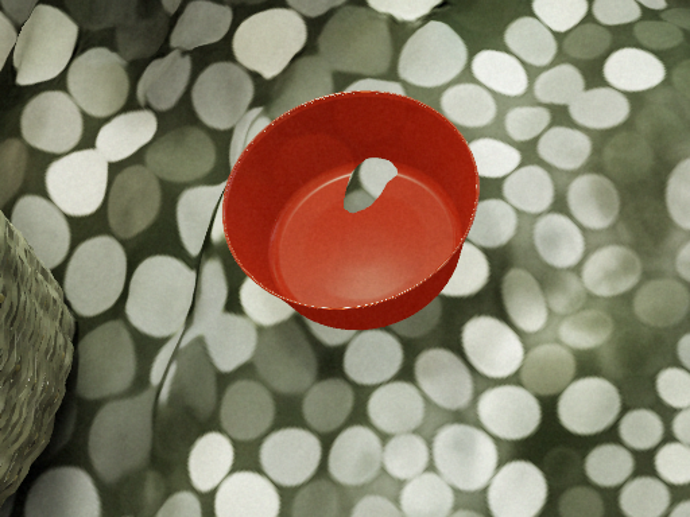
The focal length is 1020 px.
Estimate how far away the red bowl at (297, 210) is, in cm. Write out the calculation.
Actual size ≈ 11.6 cm
Opposite edges: (287, 304), (421, 102)
Size in the image = sqrt((421 - 287)^2 + (304 - 102)^2) = 242 px
Depth = focal length * actual size / size in the image = 1020 * 11.6 / 242 = 48.9 cm
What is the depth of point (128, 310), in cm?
53.1
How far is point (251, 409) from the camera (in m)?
0.49
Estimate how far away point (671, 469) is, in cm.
44.0
